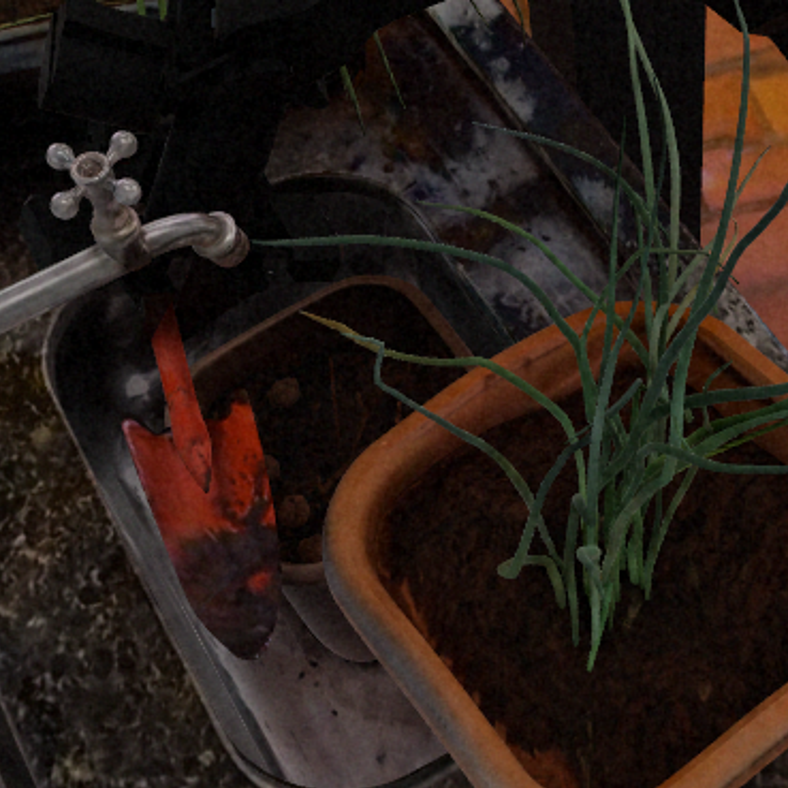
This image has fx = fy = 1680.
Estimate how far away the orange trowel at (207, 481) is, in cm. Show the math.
Real size ~ 7.3 cm
Endpoints: (147, 502), (264, 463)
Size in pixels = sqrt((264 - 147)**2 + (502 - 463)**2) = 123 px
Distance from the camera = focal length * real size / size in pixels = 1680 * 7.3 / 123 = 99.7 cm
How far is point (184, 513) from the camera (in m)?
1.014
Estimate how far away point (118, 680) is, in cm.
105.8
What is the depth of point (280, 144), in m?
1.272
